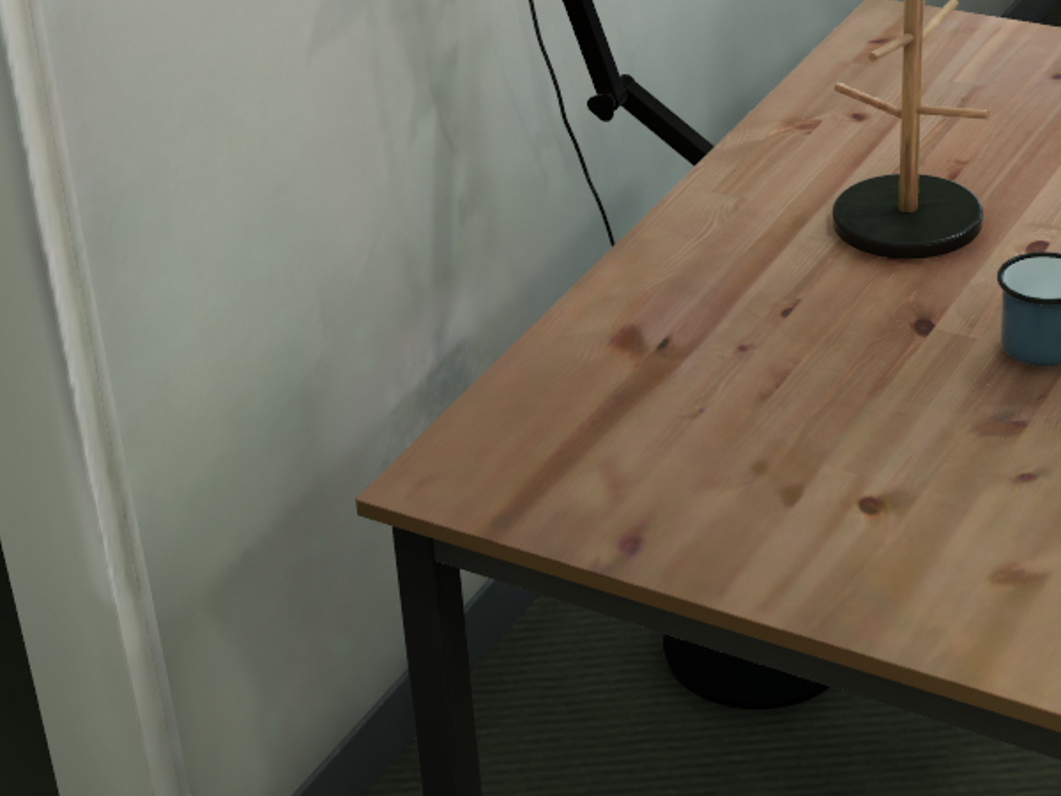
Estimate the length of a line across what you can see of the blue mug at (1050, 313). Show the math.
True size: about 11.3 cm
Edges: (1050, 252), (1050, 365)
Apparent size = 365 - 252 = 113 px
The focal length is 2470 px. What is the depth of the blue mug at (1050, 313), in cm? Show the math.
Distance from the camera = focal length * true size / apparent size = 2470 * 11.3 / 113 = 247.0 cm
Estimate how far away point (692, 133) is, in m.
2.881
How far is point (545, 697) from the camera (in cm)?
313.9
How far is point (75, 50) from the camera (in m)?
2.267
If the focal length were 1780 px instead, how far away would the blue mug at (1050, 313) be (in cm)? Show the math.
Distance from the camera = focal length * true size / apparent size = 1780 * 11.3 / 113 = 178.0 cm
